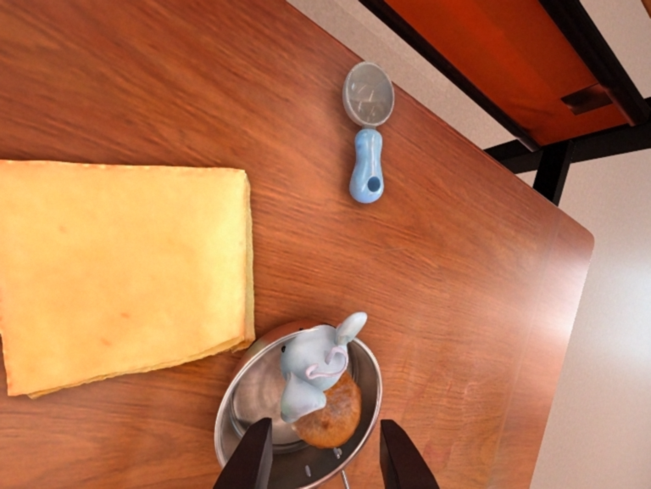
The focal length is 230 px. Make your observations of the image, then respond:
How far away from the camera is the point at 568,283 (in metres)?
0.277

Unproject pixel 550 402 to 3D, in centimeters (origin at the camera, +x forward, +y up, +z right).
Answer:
(28.0, -19.2, 27.4)

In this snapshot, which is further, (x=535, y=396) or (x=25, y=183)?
(x=535, y=396)

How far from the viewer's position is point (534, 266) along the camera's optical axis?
0.819ft

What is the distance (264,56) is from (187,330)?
0.163 metres

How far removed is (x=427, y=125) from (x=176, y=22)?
0.173 metres

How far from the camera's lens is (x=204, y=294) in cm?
12.3

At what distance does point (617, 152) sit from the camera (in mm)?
287

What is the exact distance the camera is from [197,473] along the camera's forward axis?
138 millimetres

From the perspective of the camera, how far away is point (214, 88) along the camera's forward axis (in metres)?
0.128

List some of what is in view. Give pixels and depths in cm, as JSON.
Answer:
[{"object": "scoop", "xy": [368, 111], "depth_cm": 16.1}, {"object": "yellow towel", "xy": [109, 278], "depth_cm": 11.2}]

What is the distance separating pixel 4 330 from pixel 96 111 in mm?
106

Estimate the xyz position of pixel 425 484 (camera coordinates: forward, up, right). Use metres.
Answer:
(0.088, -0.092, 0.038)

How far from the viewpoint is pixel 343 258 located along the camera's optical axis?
164 millimetres

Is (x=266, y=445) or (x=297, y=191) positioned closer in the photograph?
(x=266, y=445)

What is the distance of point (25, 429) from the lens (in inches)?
4.28

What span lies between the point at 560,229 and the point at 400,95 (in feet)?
0.821

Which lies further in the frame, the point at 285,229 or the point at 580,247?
the point at 580,247
